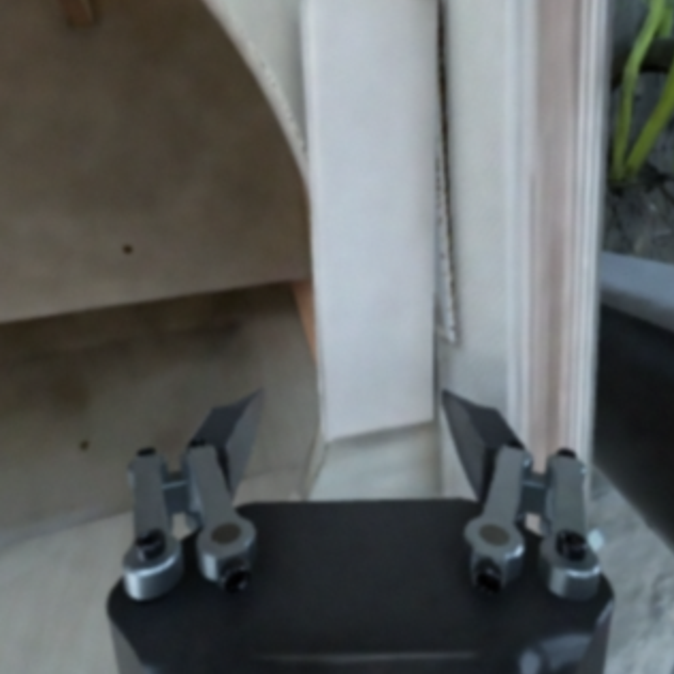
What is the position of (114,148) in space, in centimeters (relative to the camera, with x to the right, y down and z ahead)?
(-20.5, -18.0, 40.7)

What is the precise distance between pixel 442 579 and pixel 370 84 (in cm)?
16.0

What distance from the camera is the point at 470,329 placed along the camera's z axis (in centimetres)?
19.1

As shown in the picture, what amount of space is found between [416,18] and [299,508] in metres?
0.175

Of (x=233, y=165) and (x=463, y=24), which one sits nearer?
(x=463, y=24)

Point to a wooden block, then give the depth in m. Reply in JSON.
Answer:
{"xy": [384, 348], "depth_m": 0.192}

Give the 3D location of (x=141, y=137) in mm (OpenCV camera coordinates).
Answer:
(-182, -192, 411)

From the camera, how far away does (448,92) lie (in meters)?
0.171

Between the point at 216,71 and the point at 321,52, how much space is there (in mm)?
324

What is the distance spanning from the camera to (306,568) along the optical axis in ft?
0.295

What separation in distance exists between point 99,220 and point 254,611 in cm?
42.9

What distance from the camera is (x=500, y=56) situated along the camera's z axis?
0.464 ft

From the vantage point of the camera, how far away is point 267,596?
0.084m

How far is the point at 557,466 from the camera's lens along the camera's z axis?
0.359ft

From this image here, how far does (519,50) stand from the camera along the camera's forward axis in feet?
0.458

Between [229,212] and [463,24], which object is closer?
[463,24]

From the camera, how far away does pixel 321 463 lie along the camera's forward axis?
0.719ft

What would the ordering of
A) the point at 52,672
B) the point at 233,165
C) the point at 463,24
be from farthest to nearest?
the point at 233,165, the point at 52,672, the point at 463,24
